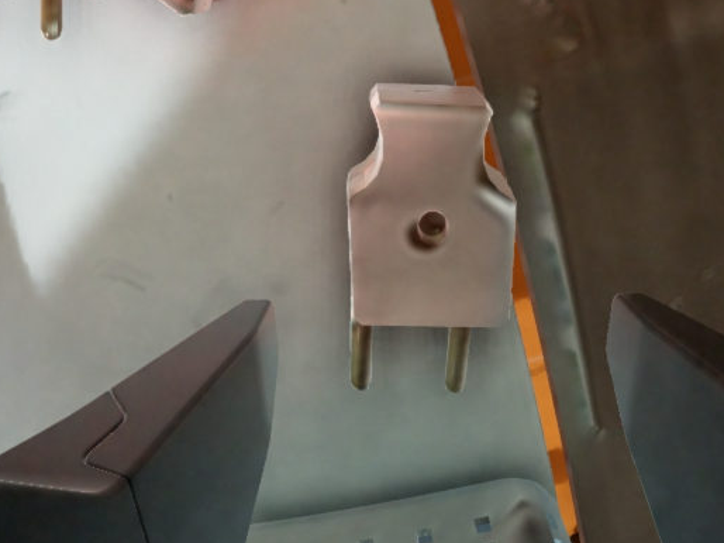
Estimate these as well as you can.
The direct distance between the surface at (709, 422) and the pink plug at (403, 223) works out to 6.6 centimetres.
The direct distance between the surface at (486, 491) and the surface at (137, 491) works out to 12.1 centimetres.
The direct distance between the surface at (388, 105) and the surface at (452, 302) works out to 3.8 centimetres.
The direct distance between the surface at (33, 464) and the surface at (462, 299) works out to 8.9 centimetres.
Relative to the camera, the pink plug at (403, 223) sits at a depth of 12.8 centimetres.
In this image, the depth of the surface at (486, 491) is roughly 16.6 centimetres.
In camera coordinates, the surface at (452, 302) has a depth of 13.5 centimetres.
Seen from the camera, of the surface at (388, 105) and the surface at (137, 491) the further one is the surface at (388, 105).
